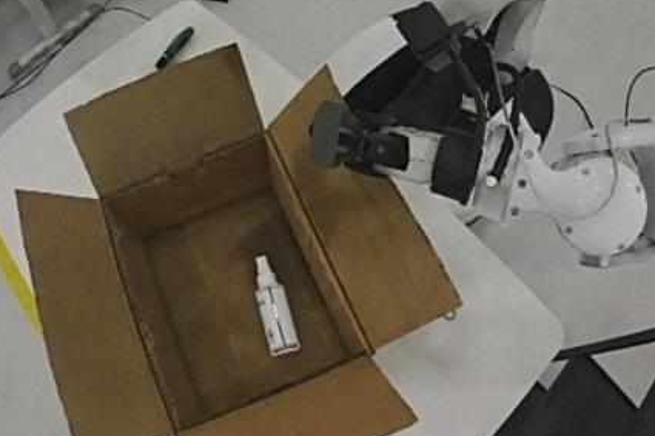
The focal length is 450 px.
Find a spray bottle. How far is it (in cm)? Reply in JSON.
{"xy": [276, 313], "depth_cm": 59.1}
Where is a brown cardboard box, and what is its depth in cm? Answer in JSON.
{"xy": [188, 167], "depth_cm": 55.1}
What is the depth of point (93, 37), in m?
1.604
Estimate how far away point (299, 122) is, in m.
0.509
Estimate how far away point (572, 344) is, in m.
1.245
